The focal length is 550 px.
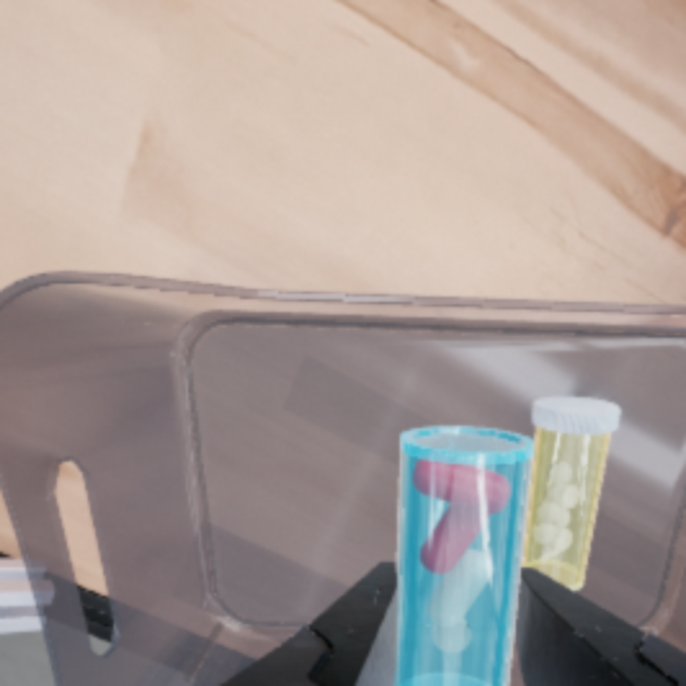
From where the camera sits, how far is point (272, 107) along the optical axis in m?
0.191

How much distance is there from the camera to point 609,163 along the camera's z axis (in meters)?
0.179

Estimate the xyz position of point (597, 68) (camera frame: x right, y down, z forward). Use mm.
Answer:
(74, -67, 179)

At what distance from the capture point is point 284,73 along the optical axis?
7.49 inches

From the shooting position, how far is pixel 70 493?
20.6 cm

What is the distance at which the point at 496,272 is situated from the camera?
18.4 centimetres

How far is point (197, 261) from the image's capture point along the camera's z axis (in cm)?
19.6

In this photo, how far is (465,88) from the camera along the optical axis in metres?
0.184

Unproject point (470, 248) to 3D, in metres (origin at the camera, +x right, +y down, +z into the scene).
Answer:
(0.043, -0.022, 0.185)

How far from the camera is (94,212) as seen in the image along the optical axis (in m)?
0.199

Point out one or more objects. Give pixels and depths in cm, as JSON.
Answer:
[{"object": "blue pill bottle", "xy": [483, 517], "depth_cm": 7.8}]
